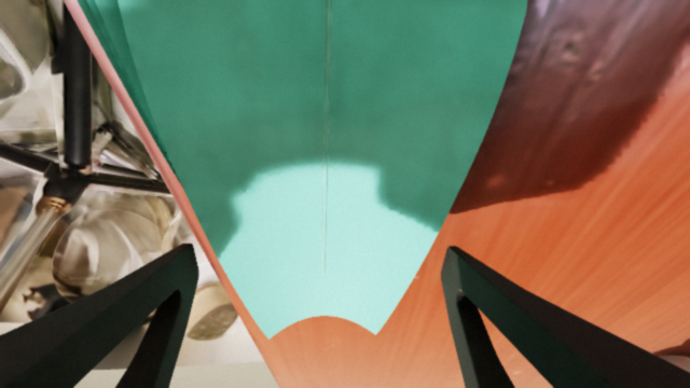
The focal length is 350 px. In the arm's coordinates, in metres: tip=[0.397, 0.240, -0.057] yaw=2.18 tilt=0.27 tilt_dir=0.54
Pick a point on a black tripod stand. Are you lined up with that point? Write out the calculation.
Black tripod stand: at (78, 130)
Going straight down, the gripper lands at: (323, 233)
Gap right in the image: about -0.299 m
Gap up in the image: about -0.171 m (as if seen from straight overhead; perspective puts the point's pixel above the landing spot)
Image right, in the arm's axes = (cos(yaw), sin(yaw)) = (cos(2.18), sin(2.18)) = (-0.572, 0.820)
Image up, in the arm's axes = (-sin(yaw), cos(yaw)) = (-0.820, -0.572)
Move = gap right * image right + gap up * image up = -0.299 * (-0.572, 0.820) + (-0.171) * (-0.820, -0.572) = (0.311, -0.147) m
Goal = tip + move = (0.397, 0.240) + (0.311, -0.147) = (0.708, 0.093) m
Distance to move = sqrt(0.311^2 + (-0.147)^2) = 0.344 m
Lined up (within 0.02 m)? 0.344 >= 0.02, so no
